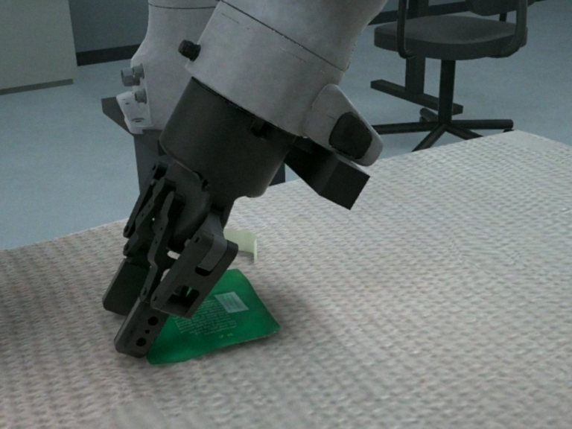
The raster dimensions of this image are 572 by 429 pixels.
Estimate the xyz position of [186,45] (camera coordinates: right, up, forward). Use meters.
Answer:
(-0.058, 0.099, 0.440)

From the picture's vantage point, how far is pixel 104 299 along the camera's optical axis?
20.34 inches

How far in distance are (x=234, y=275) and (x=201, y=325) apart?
0.071 meters

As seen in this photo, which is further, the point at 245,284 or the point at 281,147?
the point at 245,284

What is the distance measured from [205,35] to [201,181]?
3.39 inches

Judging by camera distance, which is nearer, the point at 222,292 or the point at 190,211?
the point at 190,211

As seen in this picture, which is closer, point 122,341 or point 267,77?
point 267,77

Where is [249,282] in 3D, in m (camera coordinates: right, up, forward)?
(-0.027, -0.050, 0.553)

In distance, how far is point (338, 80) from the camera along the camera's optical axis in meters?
0.453

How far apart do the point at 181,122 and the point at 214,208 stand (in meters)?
0.055

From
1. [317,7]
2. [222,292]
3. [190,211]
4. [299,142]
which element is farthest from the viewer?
[222,292]

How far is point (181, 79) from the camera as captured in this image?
840 mm

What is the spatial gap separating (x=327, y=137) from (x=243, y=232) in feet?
0.555

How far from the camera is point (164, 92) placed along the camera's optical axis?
849mm

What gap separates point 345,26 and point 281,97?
2.19 inches

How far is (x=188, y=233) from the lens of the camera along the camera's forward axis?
17.82 inches

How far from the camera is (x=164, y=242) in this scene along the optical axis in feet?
1.501

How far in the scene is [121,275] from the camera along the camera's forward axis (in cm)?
51.3

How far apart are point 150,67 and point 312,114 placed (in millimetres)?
446

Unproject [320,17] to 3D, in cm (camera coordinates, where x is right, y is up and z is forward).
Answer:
(1.9, 11.1, 42.3)

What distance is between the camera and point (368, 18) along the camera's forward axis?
44.5 cm

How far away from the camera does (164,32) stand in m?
0.831

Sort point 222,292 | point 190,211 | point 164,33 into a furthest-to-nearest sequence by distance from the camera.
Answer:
point 164,33 > point 222,292 > point 190,211
